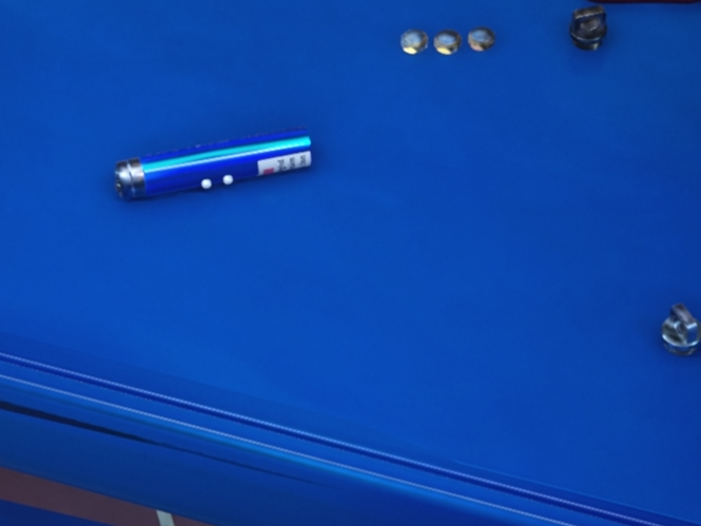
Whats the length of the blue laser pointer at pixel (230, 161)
6 centimeters
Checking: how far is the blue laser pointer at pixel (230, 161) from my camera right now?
101 centimeters
